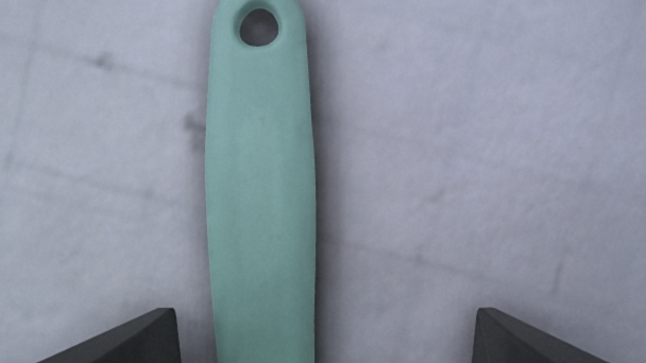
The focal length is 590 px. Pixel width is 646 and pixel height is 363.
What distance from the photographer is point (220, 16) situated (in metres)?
0.091

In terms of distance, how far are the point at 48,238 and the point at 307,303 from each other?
0.151ft

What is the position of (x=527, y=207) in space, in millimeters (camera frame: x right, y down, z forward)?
(35, 4, 101)

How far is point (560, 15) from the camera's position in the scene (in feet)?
0.320

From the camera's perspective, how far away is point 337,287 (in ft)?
0.336

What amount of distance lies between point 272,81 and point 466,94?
3.3 centimetres

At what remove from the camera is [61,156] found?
0.101 metres

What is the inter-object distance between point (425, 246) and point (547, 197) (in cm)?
2.3

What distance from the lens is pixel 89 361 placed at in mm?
66

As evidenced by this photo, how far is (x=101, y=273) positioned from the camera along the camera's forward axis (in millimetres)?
102

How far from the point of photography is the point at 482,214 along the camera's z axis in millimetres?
101

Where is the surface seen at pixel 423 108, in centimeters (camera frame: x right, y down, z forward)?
(1.7, -1.2, 9.9)

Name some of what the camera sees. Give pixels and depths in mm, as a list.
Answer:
- green handled beige spatula (274, 350): 95 mm

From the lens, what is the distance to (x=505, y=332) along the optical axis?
0.263 feet
